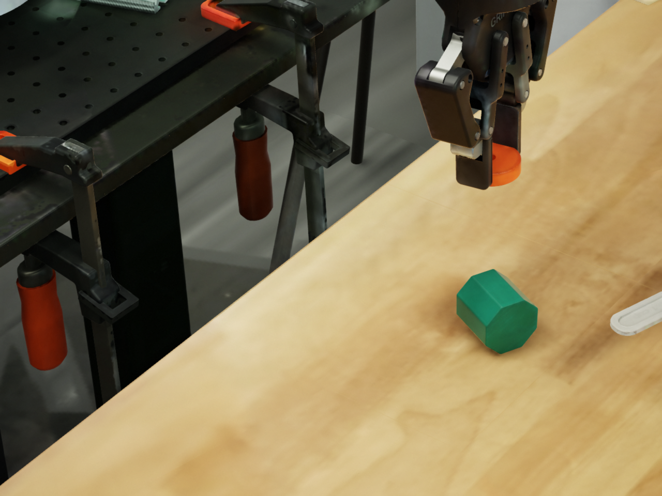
Estimate the distance between the camera and the green block at column 505, row 321. (in cm) Roughly is fine. Spell it out.
One hundred twenty-four centimetres
Find out if the grey container at column 641, row 314 is farther than 190 centimetres from the camera
No
Find the depth of the orange disc at column 501, row 176. (in cm) Roughly is fine. Spell it out.
One hundred twenty-three centimetres
Distance from camera to the surface at column 184, row 312 minus distance to the surface at column 608, row 493: what is it? (in cm) Roughly is fine. Spell it out.
Forty centimetres
